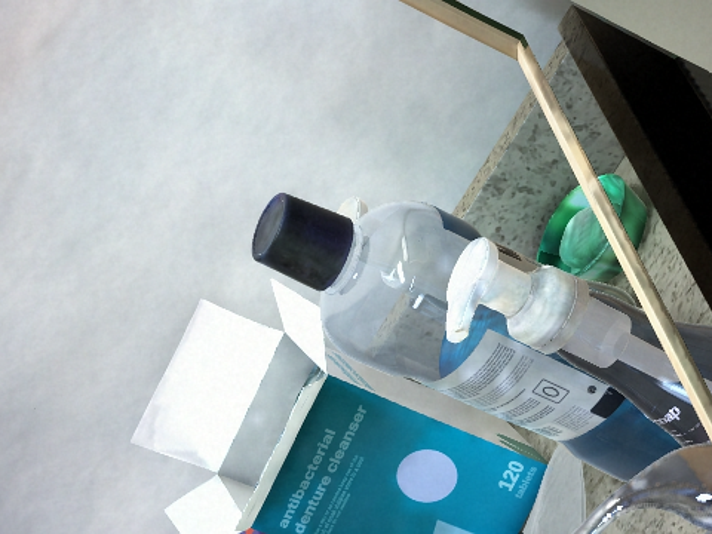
[request] Point (178, 27) is how far from the camera?
[reply] 1.78 meters
[request] I'd like the distance from the camera to point (24, 27).
[reply] 1.77 meters
[request] From the camera's point of view, is point (411, 493) more than 2 meters away?
[reply] No
[request] How far does point (616, 205) lie from the point of view of this shot?
[reply] 1.79 meters
[request] From where this photo was taken, how far away is point (429, 146)?
[reply] 1.84 meters
[request] How much distance separates the camera from point (456, 525)?
[reply] 1.75 meters
[request] In the actual world, point (616, 205) is how far from point (456, 525)?
[reply] 0.22 meters
[request] Need depth of point (263, 439) from the camera.
[reply] 1.81 meters
